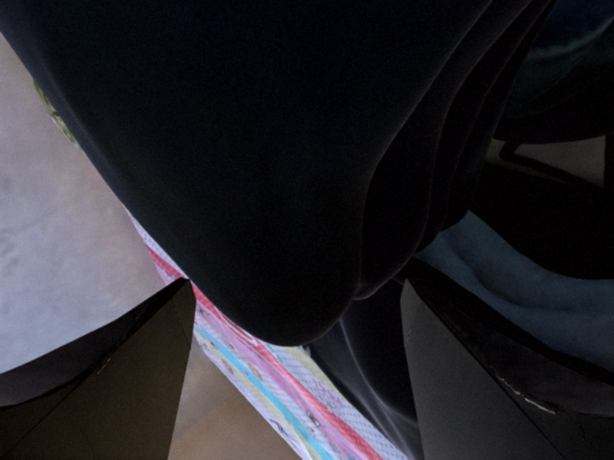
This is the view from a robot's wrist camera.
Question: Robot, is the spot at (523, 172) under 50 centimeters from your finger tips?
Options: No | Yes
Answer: Yes

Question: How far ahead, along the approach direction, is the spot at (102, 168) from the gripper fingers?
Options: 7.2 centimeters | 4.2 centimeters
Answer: 7.2 centimeters

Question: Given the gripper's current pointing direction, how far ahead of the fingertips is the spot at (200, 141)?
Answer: 2.0 centimeters.

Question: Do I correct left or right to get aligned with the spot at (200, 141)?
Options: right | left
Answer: left

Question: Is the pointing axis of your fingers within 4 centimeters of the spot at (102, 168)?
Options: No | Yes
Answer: No

